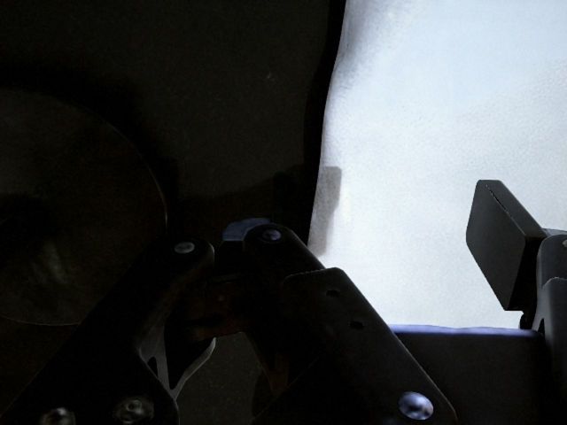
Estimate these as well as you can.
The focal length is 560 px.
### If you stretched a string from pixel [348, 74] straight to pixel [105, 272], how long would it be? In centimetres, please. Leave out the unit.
13.9

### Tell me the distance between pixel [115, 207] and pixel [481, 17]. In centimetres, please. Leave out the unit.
16.3

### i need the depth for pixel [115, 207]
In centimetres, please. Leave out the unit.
24.1

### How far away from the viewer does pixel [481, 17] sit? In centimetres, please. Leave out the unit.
20.2

